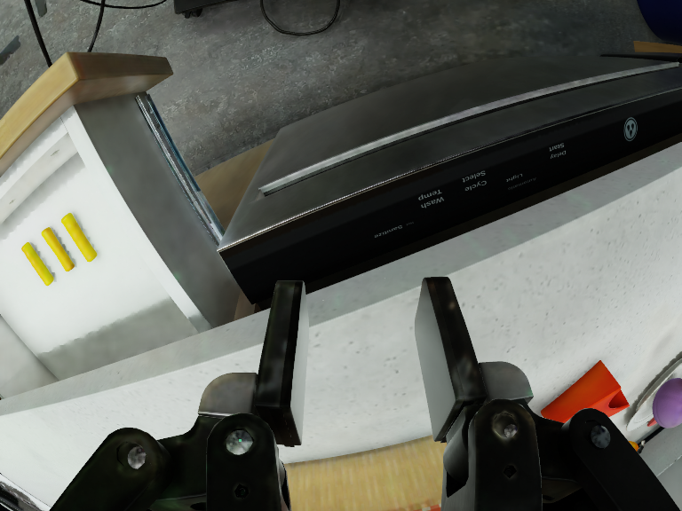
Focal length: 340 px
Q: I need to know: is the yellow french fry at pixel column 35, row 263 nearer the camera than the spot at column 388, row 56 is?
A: yes
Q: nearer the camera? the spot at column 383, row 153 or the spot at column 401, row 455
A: the spot at column 401, row 455
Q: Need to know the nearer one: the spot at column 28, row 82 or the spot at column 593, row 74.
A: the spot at column 593, row 74
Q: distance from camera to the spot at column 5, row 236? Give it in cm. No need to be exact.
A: about 26 cm
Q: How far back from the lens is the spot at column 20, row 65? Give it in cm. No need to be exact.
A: about 64 cm
